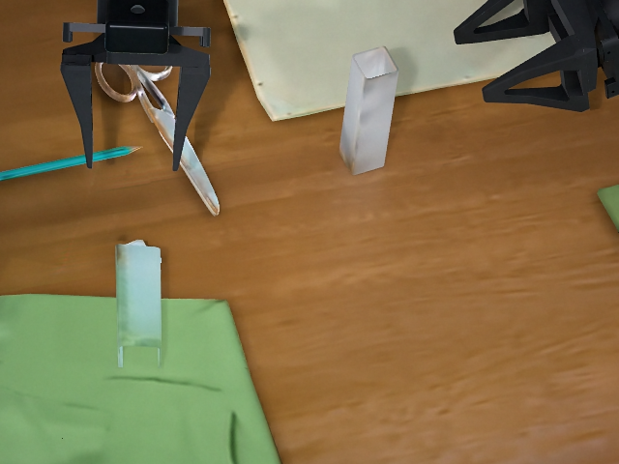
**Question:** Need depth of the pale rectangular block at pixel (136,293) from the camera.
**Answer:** Approximately 174 centimeters

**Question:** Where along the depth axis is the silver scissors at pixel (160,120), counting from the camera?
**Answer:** Approximately 188 centimeters

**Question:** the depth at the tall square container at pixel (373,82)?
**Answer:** Approximately 180 centimeters

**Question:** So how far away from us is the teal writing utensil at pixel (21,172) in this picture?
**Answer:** Approximately 184 centimeters

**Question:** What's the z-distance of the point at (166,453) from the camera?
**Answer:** Approximately 169 centimeters

